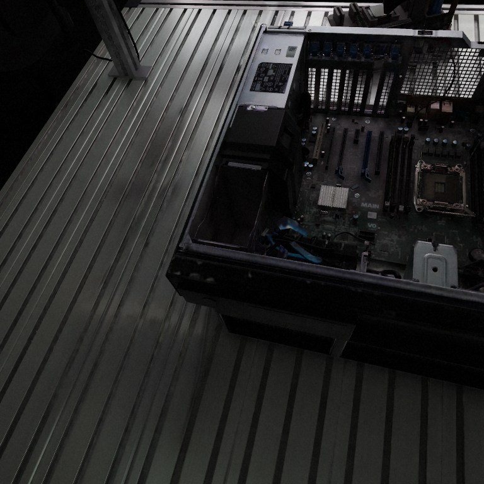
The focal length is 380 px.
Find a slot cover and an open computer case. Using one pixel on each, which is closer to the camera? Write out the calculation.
Slot cover: at (311, 63), depth ≈ 61.8 cm
Open computer case: at (406, 268), depth ≈ 47.8 cm
Compare the depths: 47.8 < 61.8
Closer: open computer case
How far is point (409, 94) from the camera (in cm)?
64.4
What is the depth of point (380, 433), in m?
0.457
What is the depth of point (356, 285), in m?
0.372
